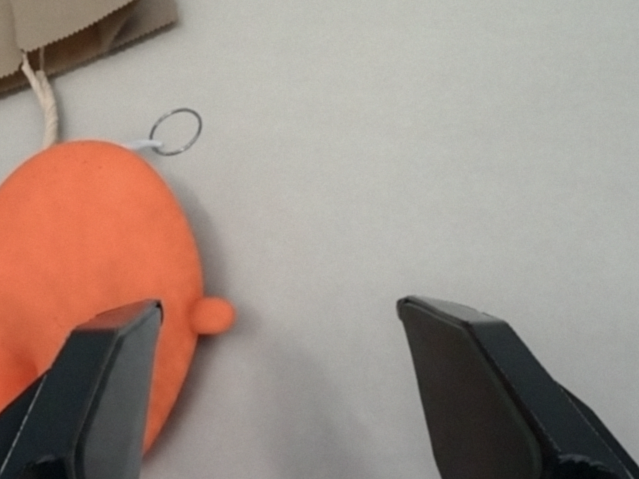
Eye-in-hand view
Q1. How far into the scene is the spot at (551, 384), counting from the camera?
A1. I'd say 0.065 m.

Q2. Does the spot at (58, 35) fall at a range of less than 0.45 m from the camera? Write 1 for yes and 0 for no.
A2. 1

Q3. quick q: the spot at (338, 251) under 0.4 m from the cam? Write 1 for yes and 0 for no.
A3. 1

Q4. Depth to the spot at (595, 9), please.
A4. That's 0.190 m.

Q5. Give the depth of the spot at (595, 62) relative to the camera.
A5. Roughly 0.180 m.

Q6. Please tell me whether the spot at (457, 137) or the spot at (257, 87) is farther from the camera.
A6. That's the spot at (257, 87).

